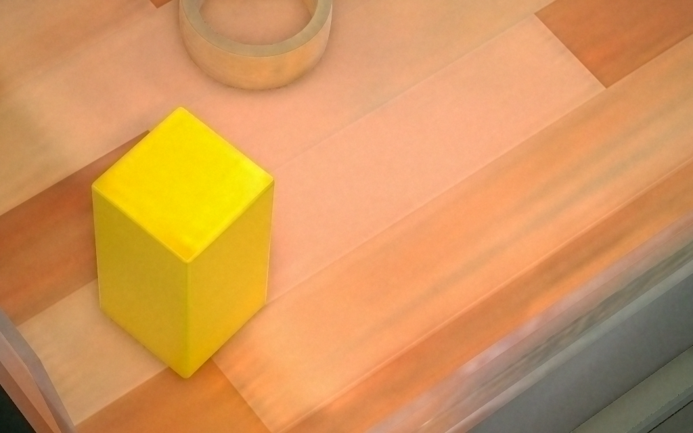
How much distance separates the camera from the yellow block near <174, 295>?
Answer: 465 millimetres
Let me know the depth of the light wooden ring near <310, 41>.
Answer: 534 millimetres
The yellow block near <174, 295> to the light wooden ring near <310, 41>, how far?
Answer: 99 millimetres
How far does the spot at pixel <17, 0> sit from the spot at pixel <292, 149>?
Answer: 87 millimetres
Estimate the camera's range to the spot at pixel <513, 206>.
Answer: 530 millimetres
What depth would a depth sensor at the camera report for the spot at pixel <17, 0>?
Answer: 553 millimetres
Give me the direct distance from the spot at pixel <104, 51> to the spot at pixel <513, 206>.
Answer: 116 millimetres
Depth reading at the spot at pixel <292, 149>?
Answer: 534 millimetres
